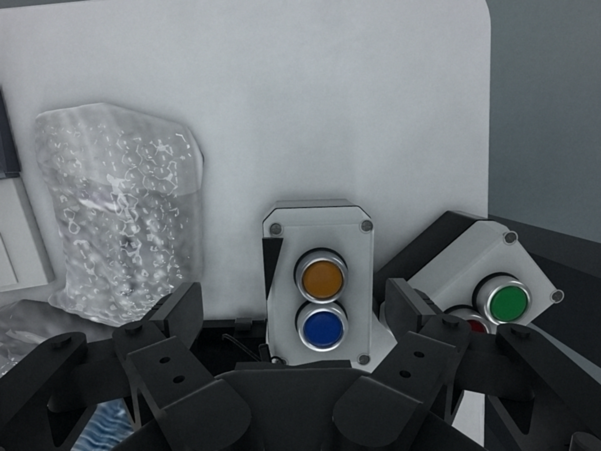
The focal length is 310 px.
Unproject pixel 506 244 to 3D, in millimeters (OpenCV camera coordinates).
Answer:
(124, 11, 187)

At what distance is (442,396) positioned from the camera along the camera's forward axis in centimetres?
7.9

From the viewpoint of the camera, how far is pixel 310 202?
0.223 m

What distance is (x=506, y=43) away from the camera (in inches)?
35.30

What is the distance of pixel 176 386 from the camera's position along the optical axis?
6.6 centimetres

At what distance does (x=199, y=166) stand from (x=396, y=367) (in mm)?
197

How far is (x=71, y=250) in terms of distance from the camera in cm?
22.1

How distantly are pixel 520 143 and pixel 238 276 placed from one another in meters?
1.056

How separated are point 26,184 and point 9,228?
3.4 cm

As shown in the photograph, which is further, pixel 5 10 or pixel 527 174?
pixel 527 174

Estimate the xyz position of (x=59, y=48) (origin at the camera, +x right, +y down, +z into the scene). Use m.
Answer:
(-0.164, -0.120, 0.212)

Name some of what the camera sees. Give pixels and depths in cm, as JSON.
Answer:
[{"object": "clear bubble wrap", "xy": [144, 176], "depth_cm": 21.4}]

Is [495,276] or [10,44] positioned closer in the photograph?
[495,276]

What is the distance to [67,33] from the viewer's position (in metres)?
0.210

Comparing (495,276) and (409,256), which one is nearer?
(495,276)

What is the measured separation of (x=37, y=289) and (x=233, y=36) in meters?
0.244

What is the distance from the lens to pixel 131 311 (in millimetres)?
229

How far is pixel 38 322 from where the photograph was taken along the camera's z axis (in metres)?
0.234
